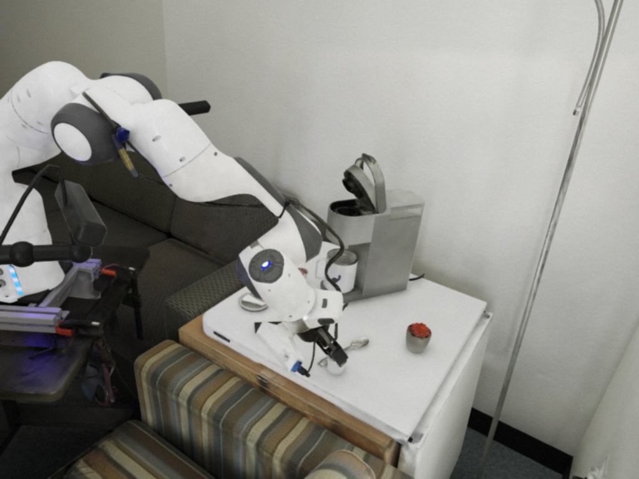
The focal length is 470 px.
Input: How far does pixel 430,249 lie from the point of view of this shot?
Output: It's roughly 1.69 m from the lens.
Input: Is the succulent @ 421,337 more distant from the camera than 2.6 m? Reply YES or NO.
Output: NO
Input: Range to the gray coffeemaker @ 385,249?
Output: Roughly 1.32 m.
